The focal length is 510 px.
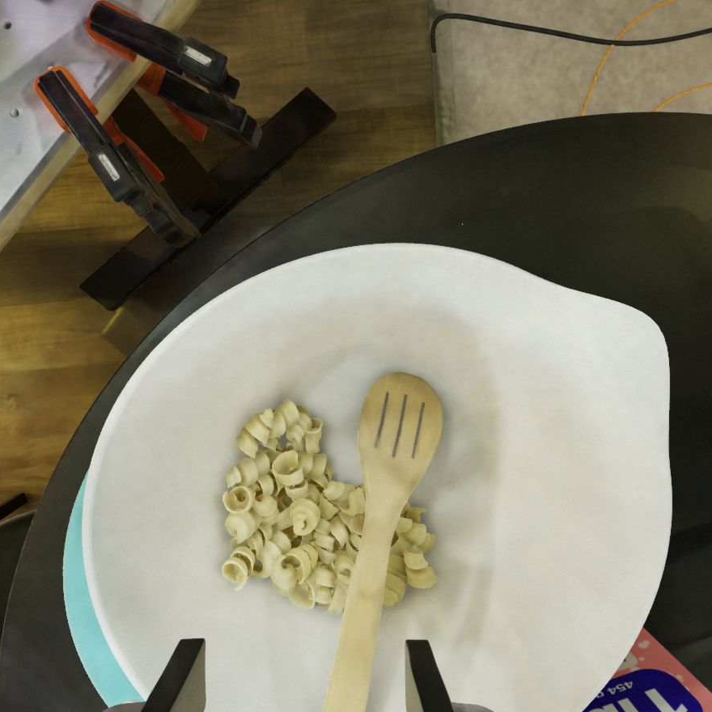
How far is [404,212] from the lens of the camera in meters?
0.40

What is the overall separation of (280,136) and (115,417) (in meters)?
0.94

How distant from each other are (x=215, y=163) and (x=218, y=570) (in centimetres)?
100.1

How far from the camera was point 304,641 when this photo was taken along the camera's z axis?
33.4 centimetres

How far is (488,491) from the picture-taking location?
1.239 feet

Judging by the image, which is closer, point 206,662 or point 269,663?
point 206,662

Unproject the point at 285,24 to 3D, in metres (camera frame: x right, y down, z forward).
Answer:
(-0.154, -0.711, 1.116)

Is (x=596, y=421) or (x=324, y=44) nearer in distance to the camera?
(x=596, y=421)

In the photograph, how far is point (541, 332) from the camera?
0.918 ft

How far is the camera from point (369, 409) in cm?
37.6

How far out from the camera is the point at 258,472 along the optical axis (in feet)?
1.20

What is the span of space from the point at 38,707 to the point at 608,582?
46.0 centimetres

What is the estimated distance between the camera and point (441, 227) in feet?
1.31

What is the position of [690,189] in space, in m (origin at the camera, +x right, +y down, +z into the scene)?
(0.257, -0.127, 0.408)

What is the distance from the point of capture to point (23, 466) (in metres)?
1.15

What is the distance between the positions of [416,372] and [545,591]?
0.17 metres

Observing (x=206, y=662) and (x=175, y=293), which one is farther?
(x=175, y=293)
